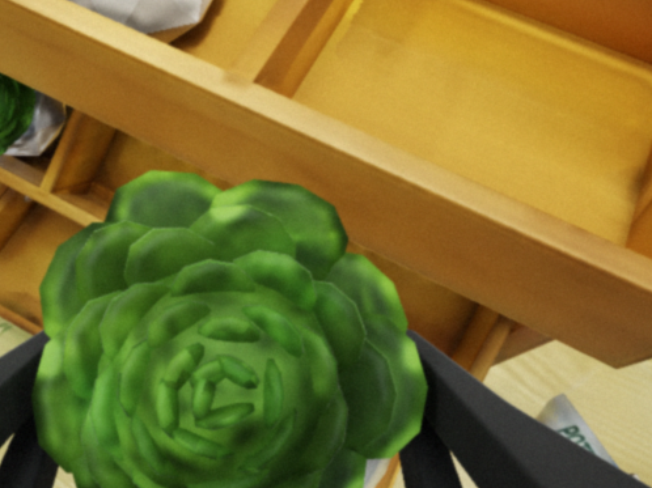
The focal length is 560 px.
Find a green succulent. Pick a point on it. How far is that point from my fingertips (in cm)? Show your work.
Where the fingertips would meet: pixel (236, 347), depth ≈ 11.7 cm
Green succulent: pixel (262, 391), depth ≈ 8.1 cm
Forward = object depth − fingertip depth = 8.1 − 11.7 = -3.6 cm
Right of the fingertips ≈ 0.5 cm
Down from the fingertips ≈ -0.2 cm
Total distance = √(forward² + right² + down²) = √((-3.6)² + 0.5² + (-0.2)²) = 3.6 cm
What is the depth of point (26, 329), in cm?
47.3
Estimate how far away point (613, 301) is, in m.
0.142
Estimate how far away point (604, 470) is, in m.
0.065
